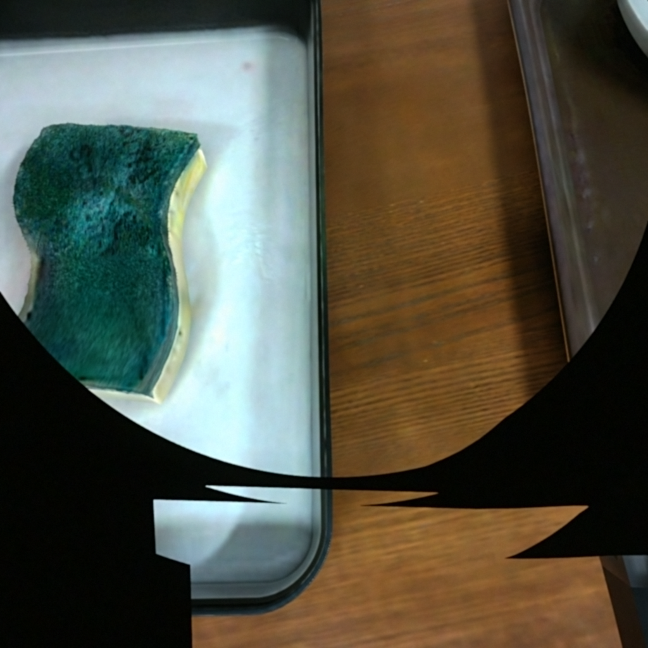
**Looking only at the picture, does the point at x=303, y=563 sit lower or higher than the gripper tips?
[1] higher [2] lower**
[2]

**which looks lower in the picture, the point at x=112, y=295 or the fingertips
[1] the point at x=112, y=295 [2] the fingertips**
[2]

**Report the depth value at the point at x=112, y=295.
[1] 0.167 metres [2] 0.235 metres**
[2]

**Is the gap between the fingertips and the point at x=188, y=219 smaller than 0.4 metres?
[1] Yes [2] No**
[1]

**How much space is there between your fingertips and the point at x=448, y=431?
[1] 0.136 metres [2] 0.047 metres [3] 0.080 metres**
[1]

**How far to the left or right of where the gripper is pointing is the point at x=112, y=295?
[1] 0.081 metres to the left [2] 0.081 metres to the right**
[1]

